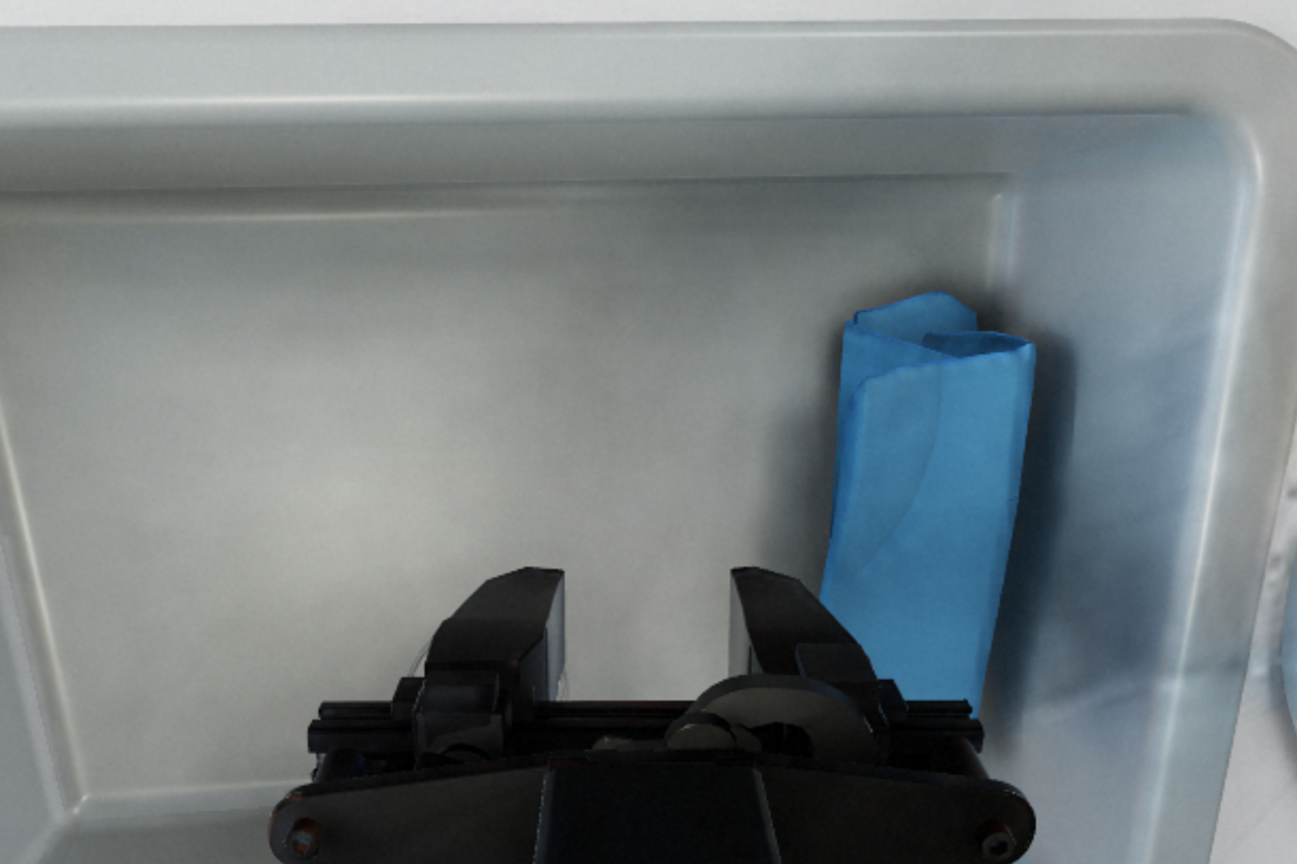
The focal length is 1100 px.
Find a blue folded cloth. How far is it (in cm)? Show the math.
Position in the image: (960, 493)
Opposite edges: (834, 487), (1016, 511)
Span in pixels = sqrt((1016 - 834)^2 + (511 - 487)^2) = 184 px
True span ≈ 3.7 cm
Depth = focal length * true span / span in pixels = 1100 * 3.7 / 184 = 22.1 cm
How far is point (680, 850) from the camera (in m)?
0.13
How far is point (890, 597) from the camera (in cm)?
22.9
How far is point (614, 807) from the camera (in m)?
0.13
